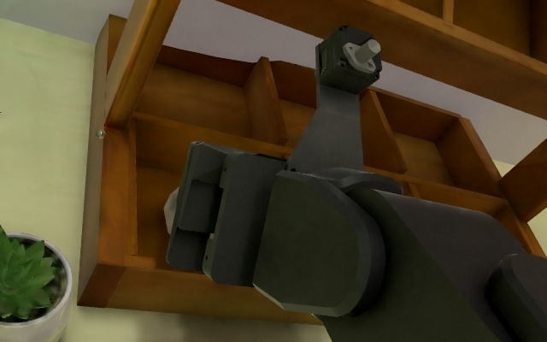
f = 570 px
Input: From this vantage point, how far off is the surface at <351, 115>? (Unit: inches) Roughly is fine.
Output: About 12 inches.
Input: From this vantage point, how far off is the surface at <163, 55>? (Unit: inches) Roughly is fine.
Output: About 20 inches.
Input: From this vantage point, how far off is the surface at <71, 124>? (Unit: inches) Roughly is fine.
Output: About 17 inches.
